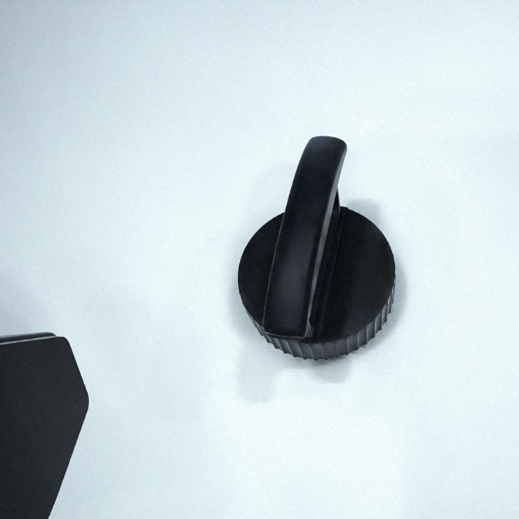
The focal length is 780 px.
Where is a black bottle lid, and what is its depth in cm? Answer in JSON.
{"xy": [330, 274], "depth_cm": 33.8}
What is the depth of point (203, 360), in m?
0.347
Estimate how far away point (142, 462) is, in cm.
32.7
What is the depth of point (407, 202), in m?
0.382
